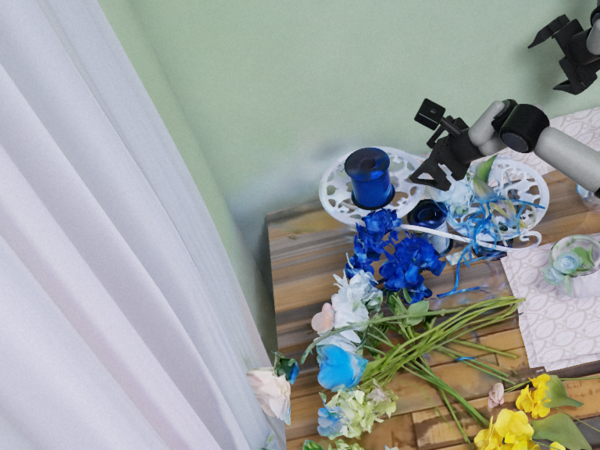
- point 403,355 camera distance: 5.3 ft
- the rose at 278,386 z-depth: 5.1 ft
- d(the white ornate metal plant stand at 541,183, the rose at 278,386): 2.3 ft
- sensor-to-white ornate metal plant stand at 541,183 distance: 5.9 ft
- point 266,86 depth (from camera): 5.8 ft
